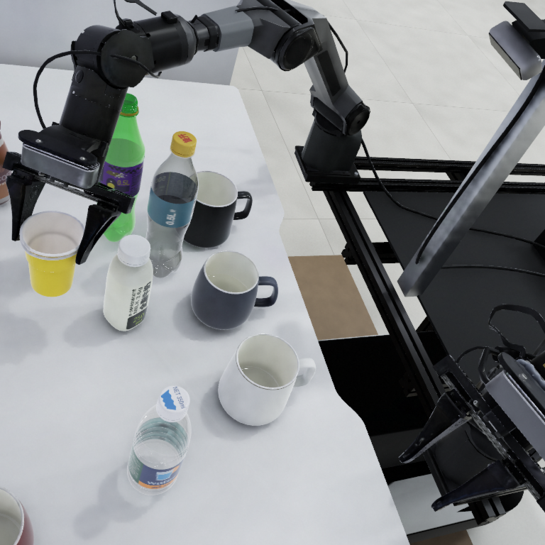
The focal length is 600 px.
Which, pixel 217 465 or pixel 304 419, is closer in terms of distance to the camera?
pixel 217 465

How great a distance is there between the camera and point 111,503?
66.9 cm

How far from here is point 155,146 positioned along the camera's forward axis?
1.09 metres

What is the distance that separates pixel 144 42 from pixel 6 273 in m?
0.39

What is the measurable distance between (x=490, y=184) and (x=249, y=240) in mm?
388

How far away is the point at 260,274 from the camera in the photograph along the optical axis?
0.96 m

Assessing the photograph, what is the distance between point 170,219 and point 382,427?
654 millimetres

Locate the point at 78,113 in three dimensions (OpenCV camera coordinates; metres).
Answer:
(-0.205, -0.168, 0.629)

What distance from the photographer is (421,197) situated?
3.997ft

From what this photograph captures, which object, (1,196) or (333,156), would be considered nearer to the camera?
(1,196)

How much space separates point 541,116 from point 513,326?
41.5 cm

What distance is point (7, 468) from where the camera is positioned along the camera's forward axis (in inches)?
26.14

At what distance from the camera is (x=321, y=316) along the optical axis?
1875 millimetres

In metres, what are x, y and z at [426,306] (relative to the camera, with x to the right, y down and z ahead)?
(0.262, 0.057, 1.014)

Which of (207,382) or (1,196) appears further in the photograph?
(1,196)

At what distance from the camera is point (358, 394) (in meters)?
1.23

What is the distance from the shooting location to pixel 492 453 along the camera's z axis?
0.70 m
